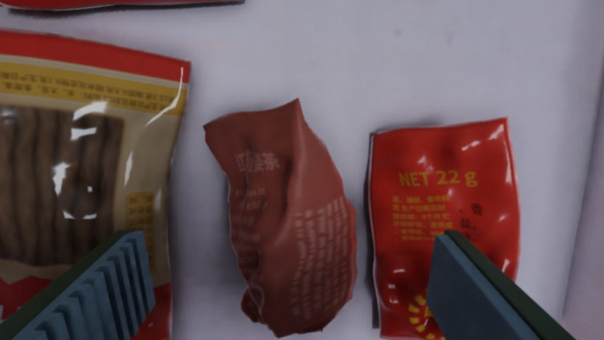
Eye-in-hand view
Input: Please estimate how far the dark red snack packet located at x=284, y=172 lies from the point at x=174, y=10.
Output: about 74 millimetres
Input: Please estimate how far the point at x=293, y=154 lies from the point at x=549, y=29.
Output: about 138 millimetres
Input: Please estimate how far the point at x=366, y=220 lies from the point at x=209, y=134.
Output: about 77 millimetres
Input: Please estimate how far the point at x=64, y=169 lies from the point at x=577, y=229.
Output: about 233 millimetres
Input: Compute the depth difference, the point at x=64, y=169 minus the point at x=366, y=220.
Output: about -35 millimetres
